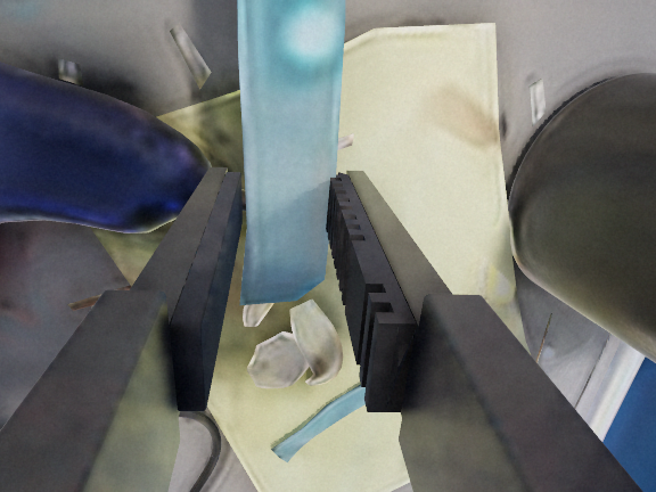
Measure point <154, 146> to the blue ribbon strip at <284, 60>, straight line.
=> about 4.2 cm
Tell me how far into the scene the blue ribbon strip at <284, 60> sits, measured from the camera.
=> about 8.0 cm
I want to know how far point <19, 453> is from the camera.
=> about 2.5 cm
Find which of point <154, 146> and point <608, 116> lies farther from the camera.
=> point <608, 116>
